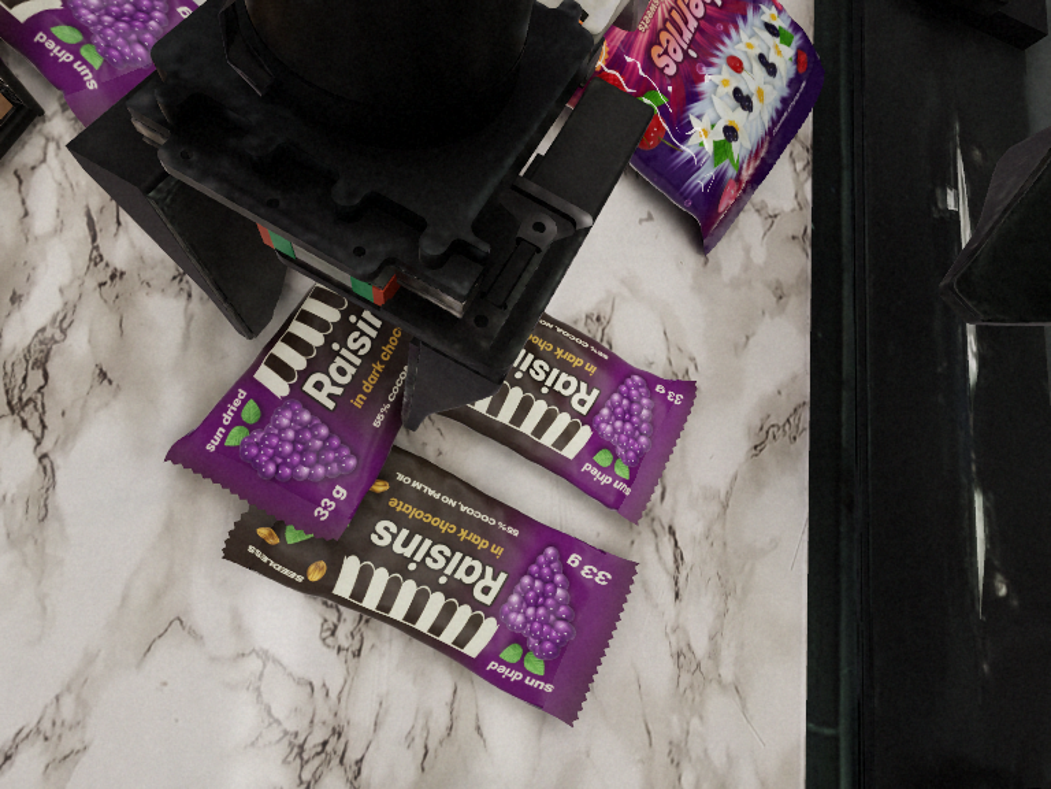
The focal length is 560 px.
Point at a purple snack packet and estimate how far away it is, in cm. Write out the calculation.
Pixel: (420, 534)
Endpoints: (400, 631), (471, 485)
Apparent size = √((471 - 400)² + (631 - 485)²) = 162 px
Physical size ≈ 5.5 cm
Distance from the camera = focal length · physical size / apparent size = 560 · 5.5 / 162 = 19.0 cm
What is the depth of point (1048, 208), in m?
0.14
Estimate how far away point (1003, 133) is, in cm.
34.0
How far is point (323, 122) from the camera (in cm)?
11.3
